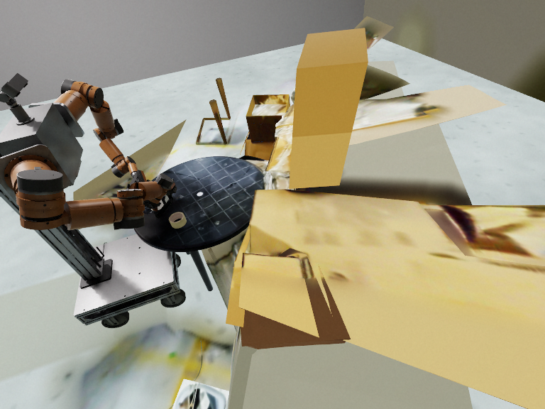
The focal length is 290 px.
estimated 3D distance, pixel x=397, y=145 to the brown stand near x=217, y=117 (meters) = 2.27
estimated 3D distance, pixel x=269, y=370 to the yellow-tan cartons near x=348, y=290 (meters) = 0.44
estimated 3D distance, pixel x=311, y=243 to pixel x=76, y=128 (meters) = 1.37
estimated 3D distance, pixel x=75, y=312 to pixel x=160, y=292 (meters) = 0.48
